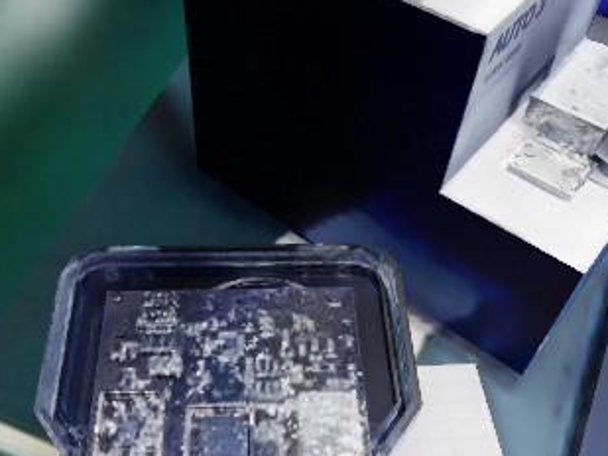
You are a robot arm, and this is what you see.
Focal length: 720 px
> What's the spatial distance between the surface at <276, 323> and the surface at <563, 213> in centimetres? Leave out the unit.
11.3
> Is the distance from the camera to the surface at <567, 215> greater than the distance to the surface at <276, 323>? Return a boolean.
True
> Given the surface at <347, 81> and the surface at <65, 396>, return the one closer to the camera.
surface at <65, 396>
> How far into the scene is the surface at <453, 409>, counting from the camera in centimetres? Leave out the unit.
28.8
